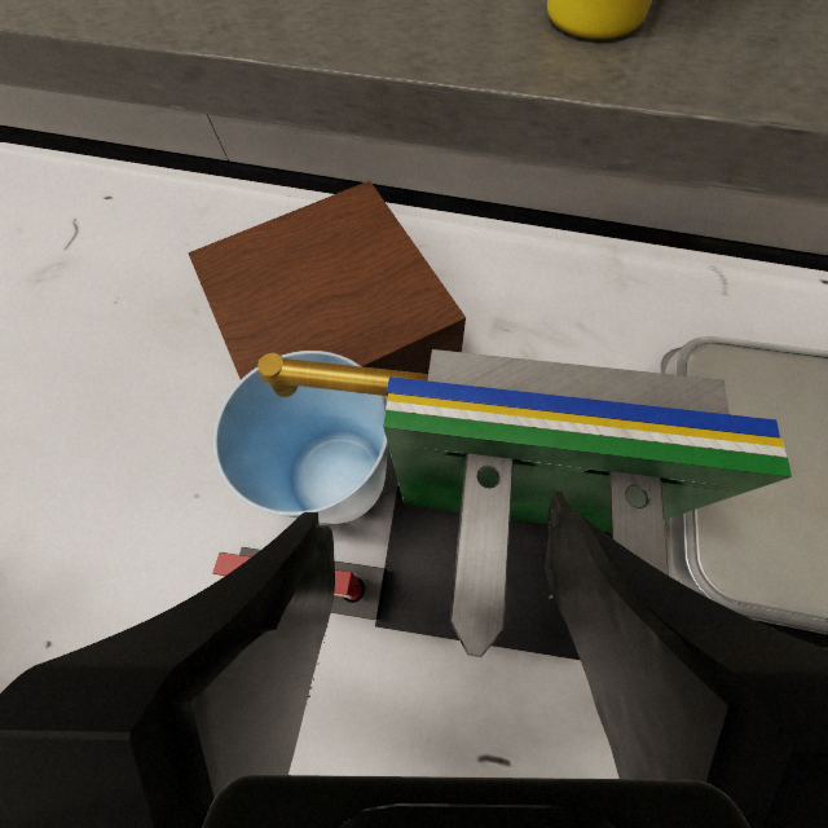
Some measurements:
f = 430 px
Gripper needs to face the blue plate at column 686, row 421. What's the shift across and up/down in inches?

Right 3.0 inches, then up 1.2 inches

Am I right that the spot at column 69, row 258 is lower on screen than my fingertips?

No

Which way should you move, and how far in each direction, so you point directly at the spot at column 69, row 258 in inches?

Left 11.1 inches, then up 3.3 inches

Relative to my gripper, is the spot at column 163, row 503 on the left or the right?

Left

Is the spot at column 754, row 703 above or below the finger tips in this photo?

Below

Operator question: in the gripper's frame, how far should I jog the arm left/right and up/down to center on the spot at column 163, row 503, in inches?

Left 6.2 inches, then down 2.3 inches

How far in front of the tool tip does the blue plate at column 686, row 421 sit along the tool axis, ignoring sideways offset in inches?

Approx. 0.8 inches

